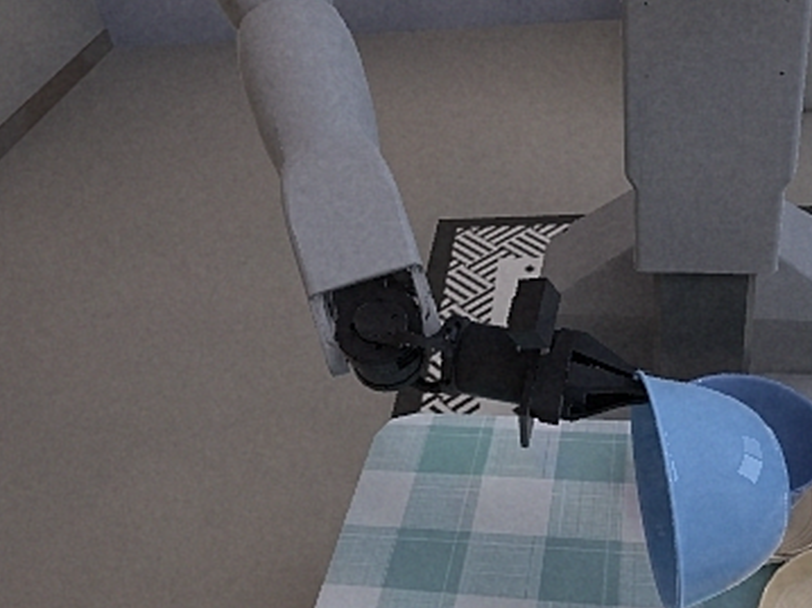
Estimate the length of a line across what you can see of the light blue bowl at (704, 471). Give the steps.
Real size ≈ 13.5 cm
Edge pixels: (696, 384), (730, 589)
Size in pixels = √((730 - 696)² + (589 - 384)²) = 208 px
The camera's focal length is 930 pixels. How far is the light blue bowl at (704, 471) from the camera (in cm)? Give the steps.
Distance from the camera = focal length × real size / size in pixels = 930 × 13.5 / 208 = 60.4 cm
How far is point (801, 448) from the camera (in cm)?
92.0
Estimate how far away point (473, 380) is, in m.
0.690
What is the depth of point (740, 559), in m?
0.595
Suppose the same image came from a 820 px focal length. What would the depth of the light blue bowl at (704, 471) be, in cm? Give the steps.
Distance from the camera = focal length × real size / size in pixels = 820 × 13.5 / 208 = 53.2 cm
